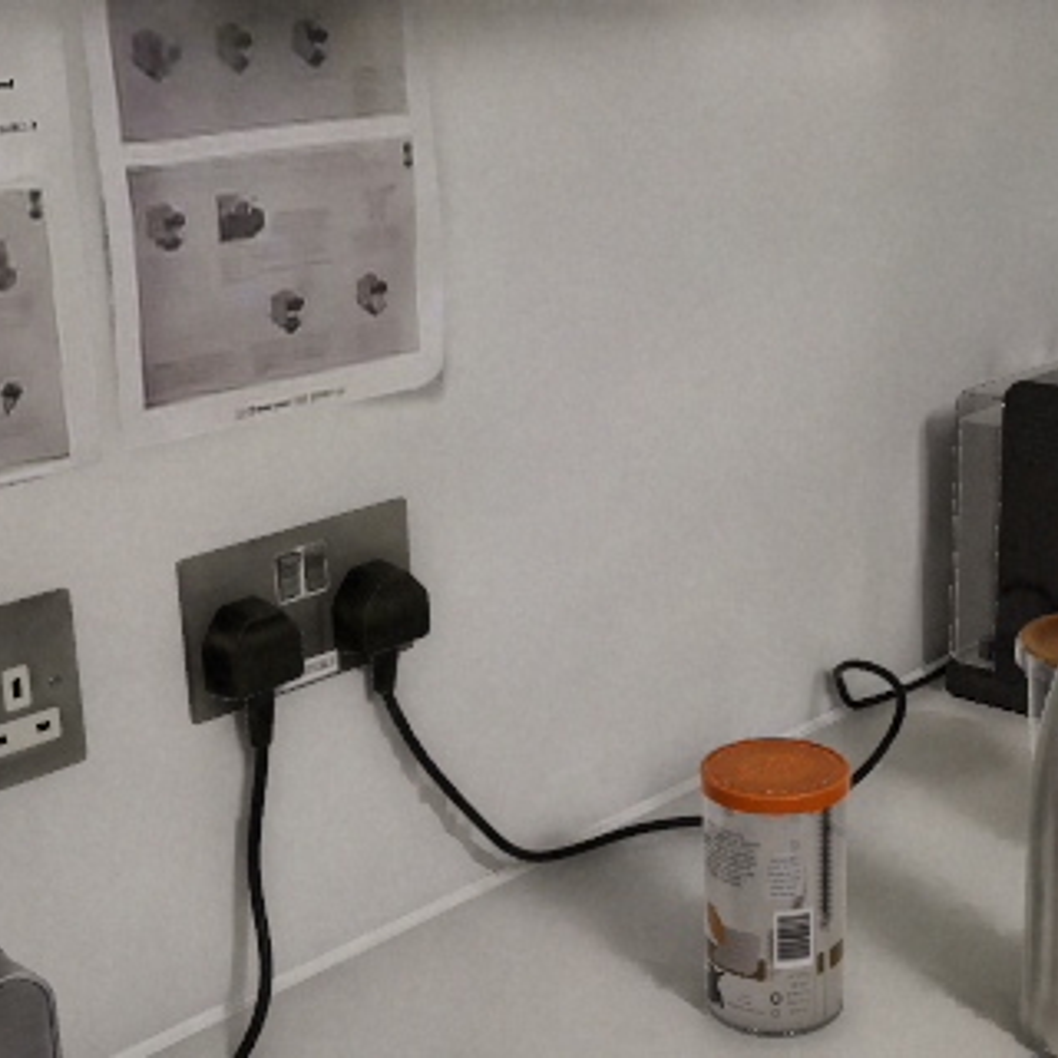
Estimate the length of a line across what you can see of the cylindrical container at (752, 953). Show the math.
Physical size ≈ 7.1 cm
Edge pixels: (704, 917), (846, 917)
Size in pixels = 846 - 704 = 142 px
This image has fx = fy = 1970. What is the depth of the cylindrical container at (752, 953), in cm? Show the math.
Distance = focal length * physical size / size in pixels = 1970 * 7.1 / 142 = 98.5 cm
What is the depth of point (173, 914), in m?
0.989
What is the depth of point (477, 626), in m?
1.115
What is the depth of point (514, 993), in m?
1.038
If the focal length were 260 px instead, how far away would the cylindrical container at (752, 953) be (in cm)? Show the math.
Distance = focal length * physical size / size in pixels = 260 * 7.1 / 142 = 13.0 cm
